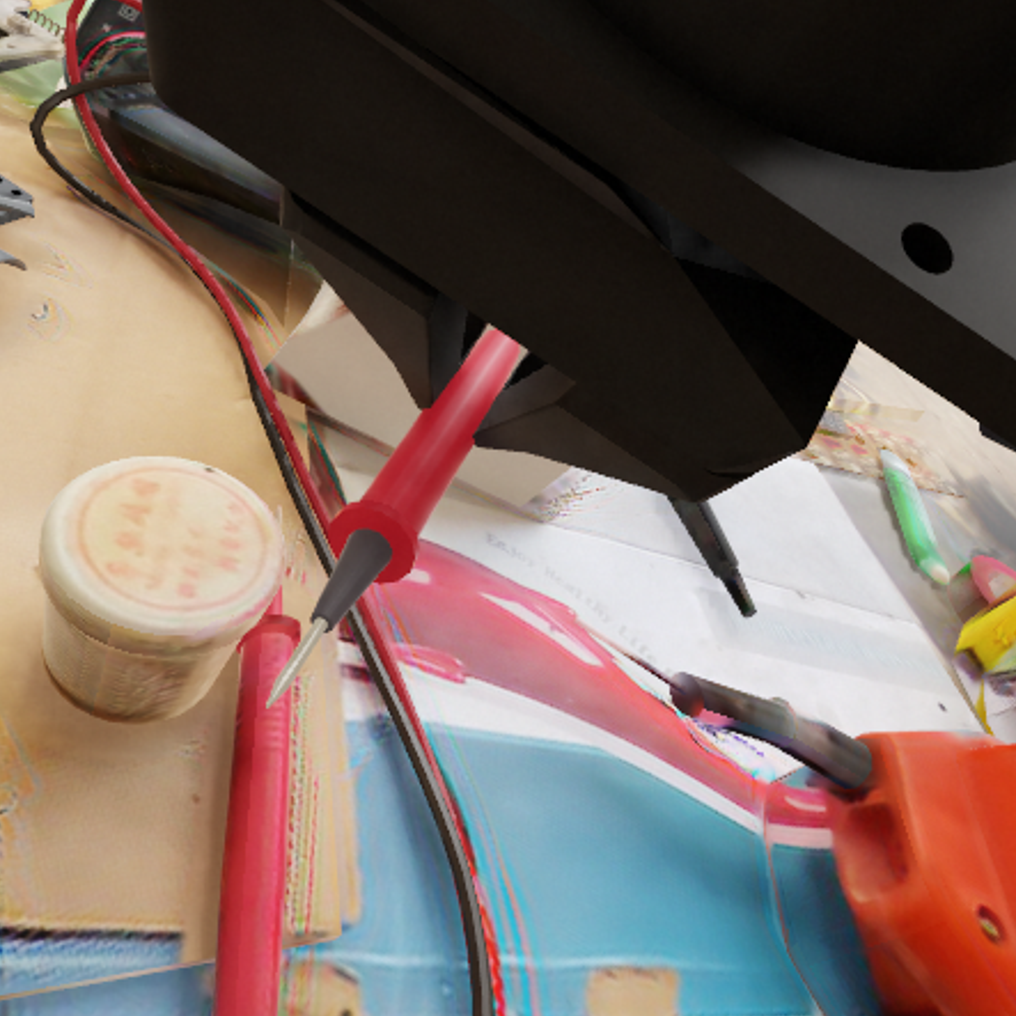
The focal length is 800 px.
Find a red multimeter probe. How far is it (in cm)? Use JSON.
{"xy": [423, 475], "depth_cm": 12.6}
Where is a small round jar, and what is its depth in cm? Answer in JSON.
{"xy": [207, 546], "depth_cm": 15.1}
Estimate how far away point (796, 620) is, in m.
0.315
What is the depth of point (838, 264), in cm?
5.3
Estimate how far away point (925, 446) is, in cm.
54.2
